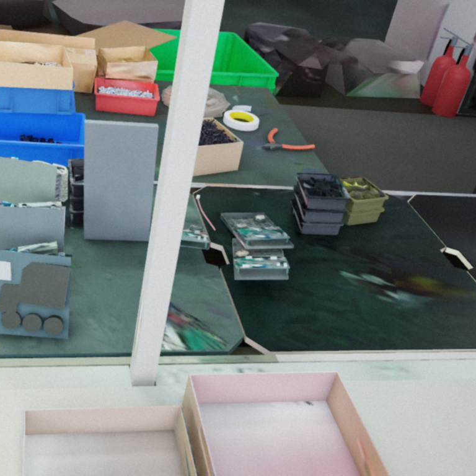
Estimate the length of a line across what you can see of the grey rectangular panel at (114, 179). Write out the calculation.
True span ≈ 14.5 cm
Opposite edges: (83, 179), (153, 181)
Span in pixels = √((153 - 83)² + (181 - 179)²) = 70 px
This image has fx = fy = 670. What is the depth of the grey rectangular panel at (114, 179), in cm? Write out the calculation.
Distance from the camera = focal length × true span / span in pixels = 670 × 14.5 / 70 = 138.8 cm
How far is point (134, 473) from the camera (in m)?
0.991
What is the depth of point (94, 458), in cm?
100.3
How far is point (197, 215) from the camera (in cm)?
161.4
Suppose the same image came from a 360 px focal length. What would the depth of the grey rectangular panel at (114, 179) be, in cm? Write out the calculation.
Distance from the camera = focal length × true span / span in pixels = 360 × 14.5 / 70 = 74.6 cm
